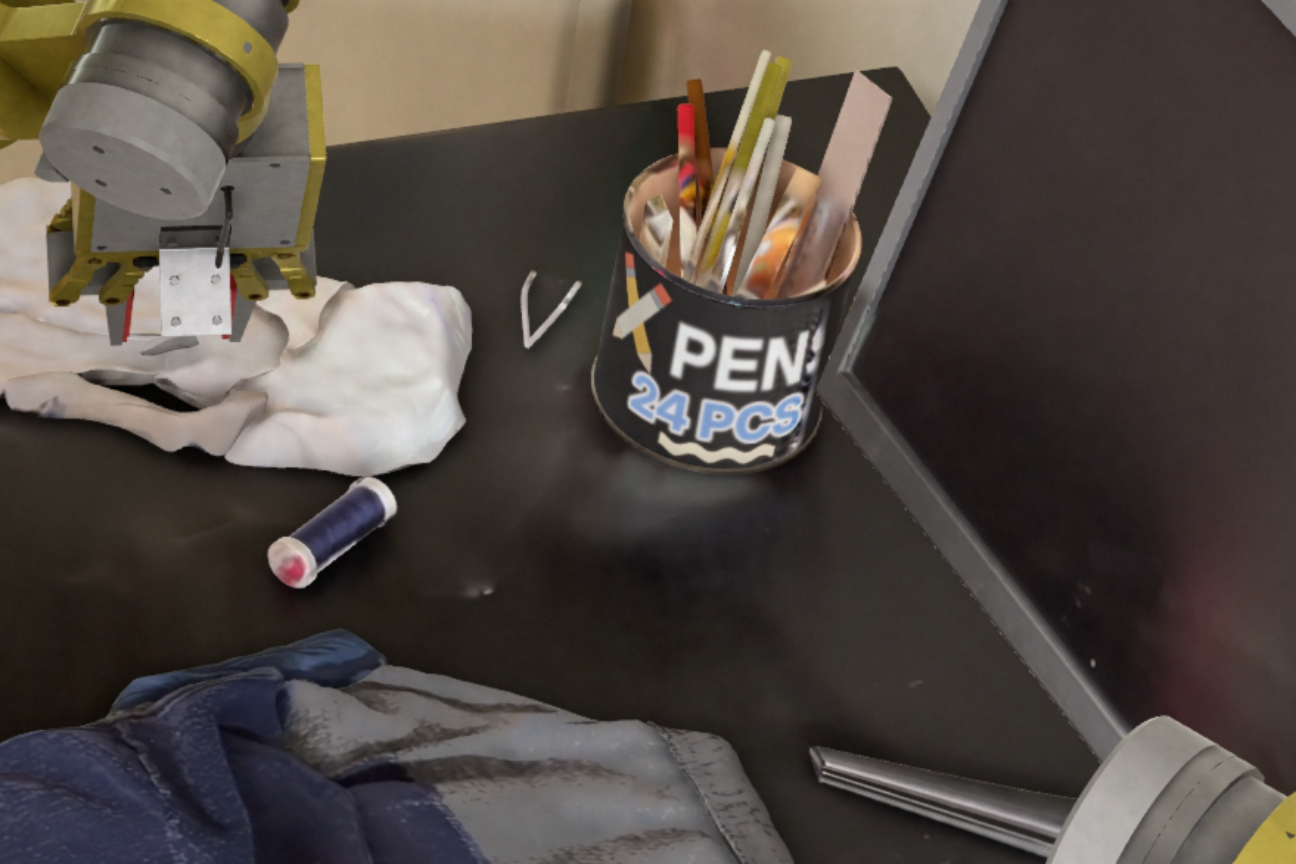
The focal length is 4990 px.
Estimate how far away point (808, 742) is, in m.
2.018
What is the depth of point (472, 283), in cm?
220.1
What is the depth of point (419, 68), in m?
2.724
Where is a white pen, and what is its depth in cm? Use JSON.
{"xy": [739, 216], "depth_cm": 212.2}
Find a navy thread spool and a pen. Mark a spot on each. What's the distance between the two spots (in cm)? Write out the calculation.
Navy thread spool: pixel (291, 563), depth ≈ 203.9 cm
Pen: pixel (689, 114), depth ≈ 211.7 cm
Gap across the image ≈ 25.1 cm
Depth gap = 211.7 - 203.9 = 7.8 cm
Total distance = √(gap across the image² + depth gap²) = √(25.1² + 7.8²) = 26.3 cm
